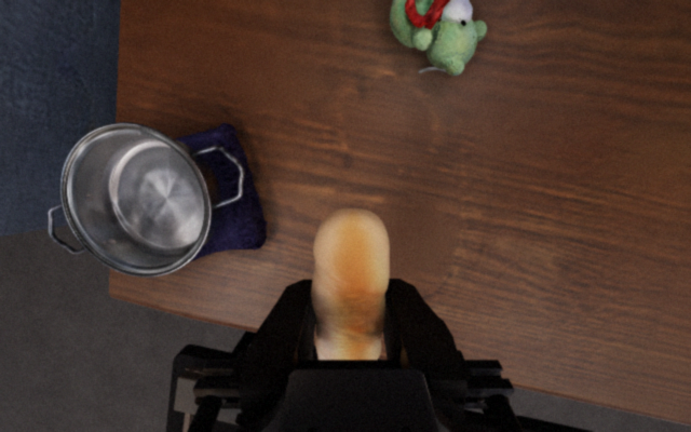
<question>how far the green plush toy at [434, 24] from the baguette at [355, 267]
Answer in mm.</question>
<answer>167 millimetres.</answer>
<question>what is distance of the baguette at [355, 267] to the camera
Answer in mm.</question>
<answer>100 millimetres.</answer>
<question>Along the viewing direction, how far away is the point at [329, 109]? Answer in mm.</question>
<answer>209 millimetres.</answer>
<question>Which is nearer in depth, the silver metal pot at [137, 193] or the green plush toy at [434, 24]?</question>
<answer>The green plush toy.</answer>
